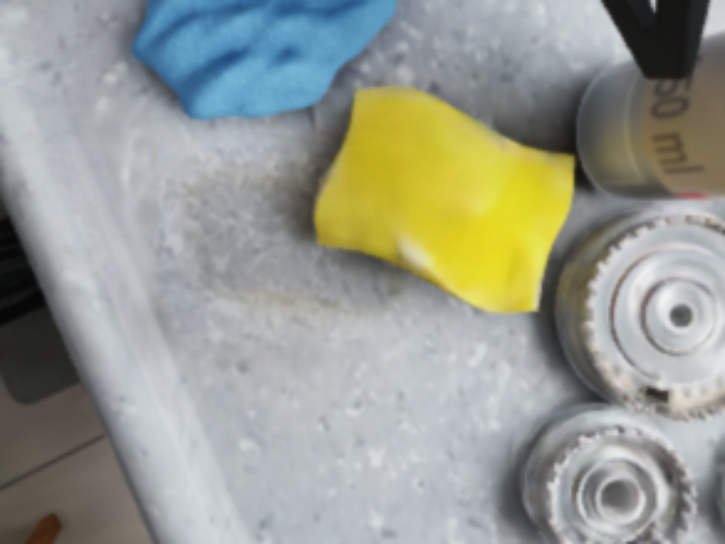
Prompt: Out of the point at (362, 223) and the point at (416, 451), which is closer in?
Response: point at (362, 223)

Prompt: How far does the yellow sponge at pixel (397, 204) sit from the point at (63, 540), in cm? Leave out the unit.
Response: 127.7

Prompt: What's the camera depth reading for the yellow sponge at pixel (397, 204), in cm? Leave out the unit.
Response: 23.4

